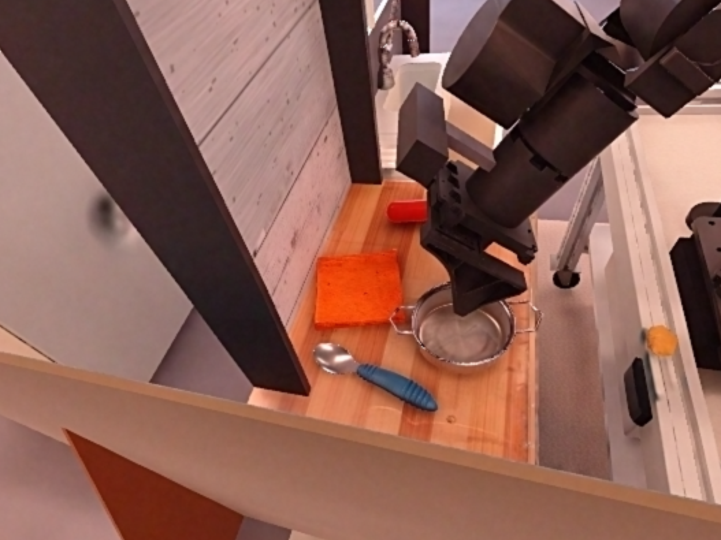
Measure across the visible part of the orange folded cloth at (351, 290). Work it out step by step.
True size ≈ 9.5 cm
Edges: (316, 294), (400, 285)
Apparent size = sqrt((400 - 316)^2 + (294 - 285)^2) = 84 px
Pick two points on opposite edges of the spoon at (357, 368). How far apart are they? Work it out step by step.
True size ≈ 13.1 cm
Edges: (313, 351), (434, 400)
Apparent size = sqrt((434 - 313)^2 + (400 - 351)^2) = 131 px
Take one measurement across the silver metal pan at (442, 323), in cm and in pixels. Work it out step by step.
True size ≈ 11.4 cm
Edges: (392, 313), (511, 342)
Apparent size = sqrt((511 - 392)^2 + (342 - 313)^2) = 122 px
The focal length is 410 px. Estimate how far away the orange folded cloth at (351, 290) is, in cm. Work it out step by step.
Depth = focal length * true size / apparent size = 410 * 9.5 / 84 = 46.4 cm
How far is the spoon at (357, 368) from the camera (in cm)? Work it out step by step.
Depth = focal length * true size / apparent size = 410 * 13.1 / 131 = 41.0 cm
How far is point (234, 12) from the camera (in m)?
0.291
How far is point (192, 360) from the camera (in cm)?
108.7
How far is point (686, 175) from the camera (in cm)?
57.1
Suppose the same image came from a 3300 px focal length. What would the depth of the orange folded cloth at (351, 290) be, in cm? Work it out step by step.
Depth = focal length * true size / apparent size = 3300 * 9.5 / 84 = 373.2 cm
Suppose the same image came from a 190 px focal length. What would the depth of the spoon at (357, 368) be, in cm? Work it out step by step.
Depth = focal length * true size / apparent size = 190 * 13.1 / 131 = 19.0 cm
